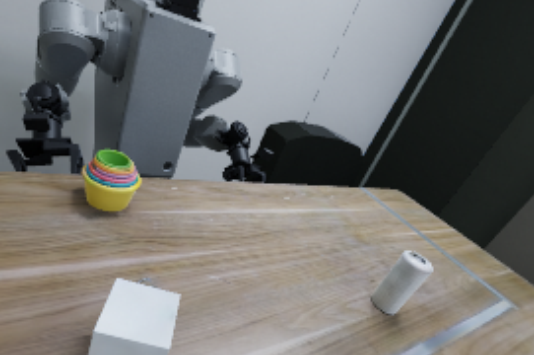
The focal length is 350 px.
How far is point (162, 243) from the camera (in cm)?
51.5
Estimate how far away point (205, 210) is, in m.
0.637
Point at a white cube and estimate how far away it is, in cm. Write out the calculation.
Position in the image: (148, 316)
Edges: (94, 325), (171, 344)
Span in the image = sqrt((171 - 94)^2 + (344 - 325)^2) = 79 px
Real span ≈ 6.7 cm
Depth = focal length * real span / span in the image = 350 * 6.7 / 79 = 29.7 cm
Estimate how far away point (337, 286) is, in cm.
58.2
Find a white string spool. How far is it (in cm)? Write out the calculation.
Position in the image: (397, 294)
Edges: (377, 309), (422, 256)
Span in the image = sqrt((422 - 377)^2 + (309 - 256)^2) = 70 px
Real span ≈ 11.1 cm
Depth = focal length * real span / span in the image = 350 * 11.1 / 70 = 55.5 cm
